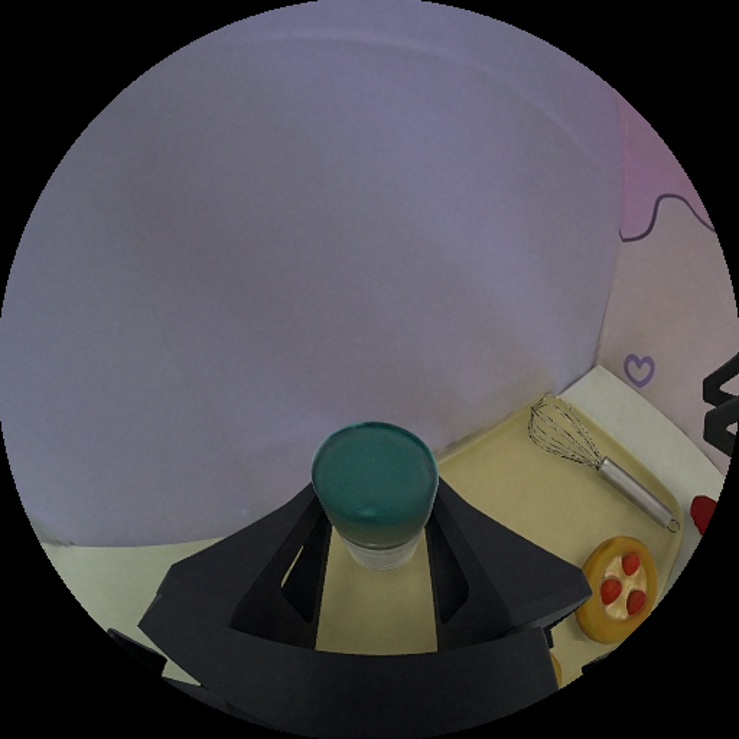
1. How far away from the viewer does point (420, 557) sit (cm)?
12.4
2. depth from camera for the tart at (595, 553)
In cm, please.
8.0
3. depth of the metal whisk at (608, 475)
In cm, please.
12.7
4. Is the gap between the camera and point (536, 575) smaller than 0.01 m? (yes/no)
No.
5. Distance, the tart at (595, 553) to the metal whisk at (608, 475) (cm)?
7.6
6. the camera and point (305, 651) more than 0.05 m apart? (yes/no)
No.
